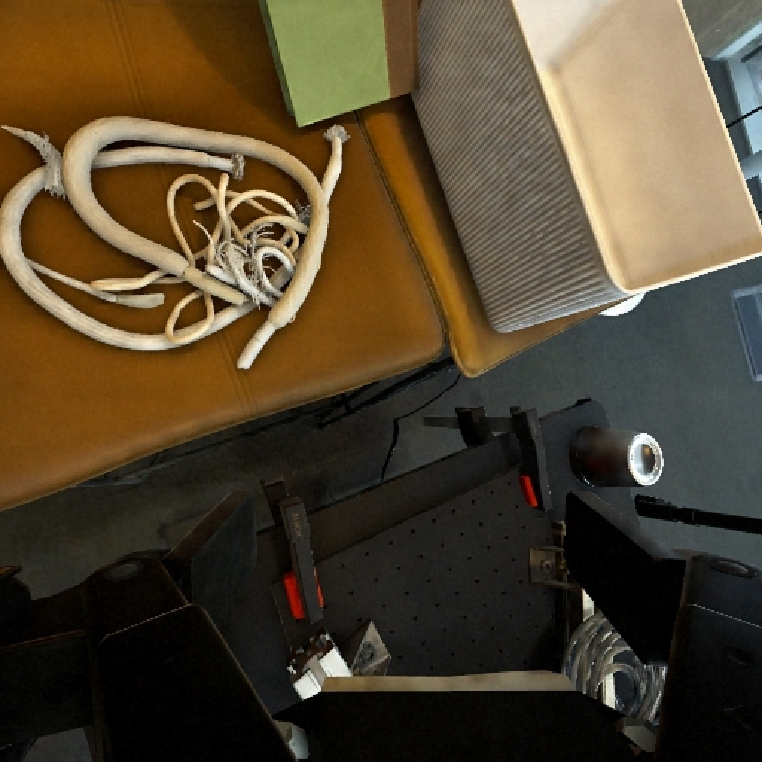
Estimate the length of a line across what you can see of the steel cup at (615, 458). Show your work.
Actual size ≈ 6.5 cm
Edge pixels: (615, 428), (615, 486)
Size in the image = 486 − 428 = 58 px
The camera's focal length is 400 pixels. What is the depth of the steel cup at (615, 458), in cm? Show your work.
Distance = focal length × actual size / size in the image = 400 × 6.5 / 58 = 44.8 cm
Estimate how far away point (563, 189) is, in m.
0.34
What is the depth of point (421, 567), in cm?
39.8
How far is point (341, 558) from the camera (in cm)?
37.1
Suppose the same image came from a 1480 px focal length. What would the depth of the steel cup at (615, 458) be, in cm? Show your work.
Distance = focal length × actual size / size in the image = 1480 × 6.5 / 58 = 165.9 cm
